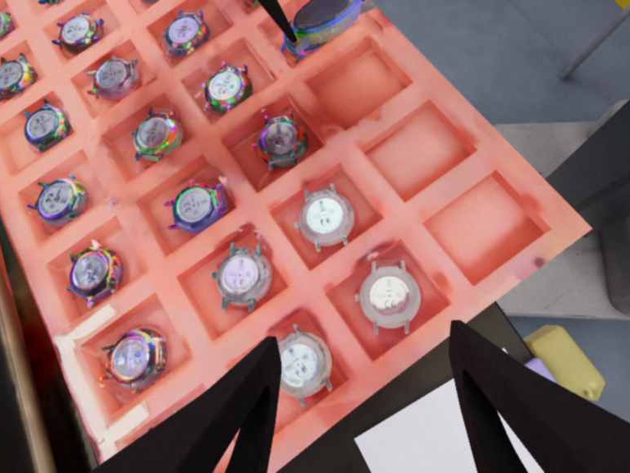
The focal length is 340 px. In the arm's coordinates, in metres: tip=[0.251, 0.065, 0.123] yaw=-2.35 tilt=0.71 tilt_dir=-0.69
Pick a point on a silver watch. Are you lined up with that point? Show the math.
Silver watch: at (98, 270)
Spot straight below the gripper: (380, 331)
Gap right in the image ≈ -0.216 m
Gap up in the image ≈ 0.055 m
Image right, in the arm's axes = (cos(yaw), sin(yaw)) = (cos(-2.35), sin(-2.35)) = (-0.703, -0.711)
Image up, in the arm's axes = (-sin(yaw), cos(yaw)) = (0.711, -0.703)
Move = gap right * image right + gap up * image up = -0.216 * (-0.703, -0.711) + 0.055 * (0.711, -0.703) = (0.191, 0.115) m
New position = tip + move = (0.251, 0.065) + (0.191, 0.115) = (0.442, 0.180) m
Length of the move = sqrt(0.191^2 + 0.115^2) = 0.223 m
Lined up (within 0.02 m)? 0.223 >= 0.02, so no
